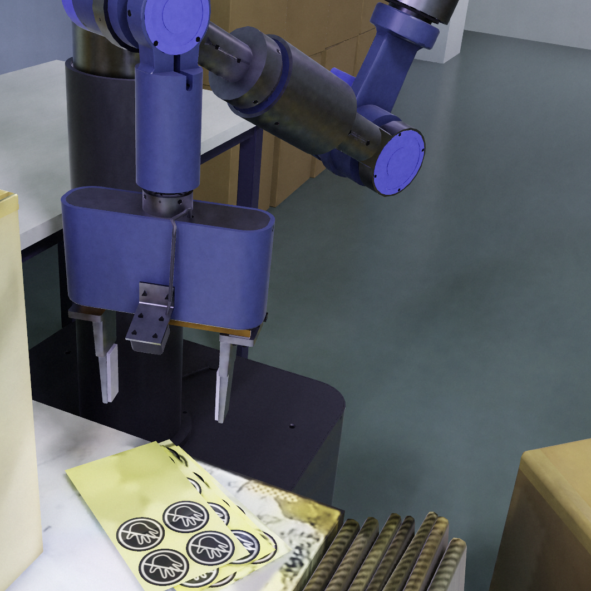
Prompt: how far behind the sticker sheet @ <213, 488>, depth-wise, is the spot at <386, 407> in m? A rough figure will do. Return JSON.
Response: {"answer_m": 1.4}

Prompt: camera to the spot at <474, 573> distance pls
Use m. A rough figure will do. Return JSON.
Response: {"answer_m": 1.7}

Prompt: which is nearer, the spot at <17, 212> or the spot at <300, 437>
Return JSON.
Response: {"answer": "spot at <17, 212>"}

Prompt: From this vantage point, how far off is the spot at <587, 417> in m? A rough figure will do. Return JSON.
Response: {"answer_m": 2.3}

Prompt: For this image, determine the depth of the spot at <349, 454>. Use m. A rough figure will do. Return JSON.
Response: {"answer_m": 2.0}

Prompt: How far does the sticker sheet @ <213, 488> sit from the spot at <349, 454> in m? A rough figure will do. Return JSON.
Response: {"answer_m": 1.3}

